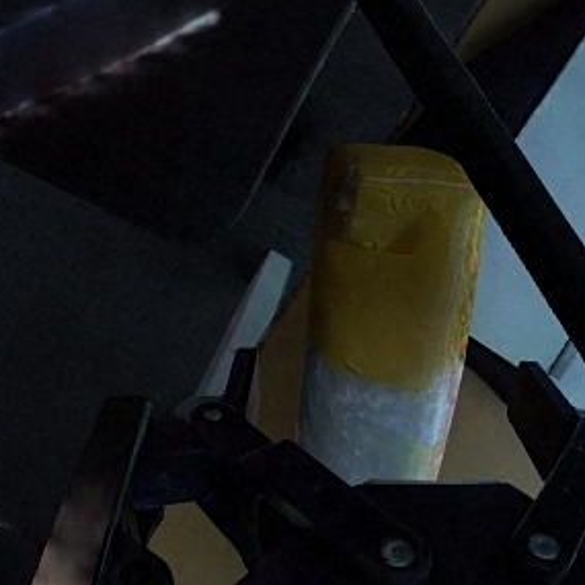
depth check: the point at (35, 247) vs the point at (327, 292), which is farther
Answer in a sentence.
=> In this photo, of the point at (35, 247) and the point at (327, 292), the more distant one is the point at (35, 247).
Compared with the point at (448, 286), is the point at (70, 294) farther from the camera? Reply YES or NO.
=> YES
Range to the point at (354, 382)? Answer in a sentence.
=> In camera coordinates, the point at (354, 382) has a depth of 196 mm.
Estimate how far from the lens the point at (267, 386) is. Answer in a sentence.
=> The point at (267, 386) appears at a camera distance of 302 mm.
How far is the point at (185, 534) from me, looking through this camera? Answer in a sentence.
=> The z-distance from the camera to the point at (185, 534) is 369 mm.
How distant is the point at (267, 386) from the point at (185, 534)? Answer in a sentence.
=> Going straight from the point at (185, 534) to the point at (267, 386) covers 166 mm.
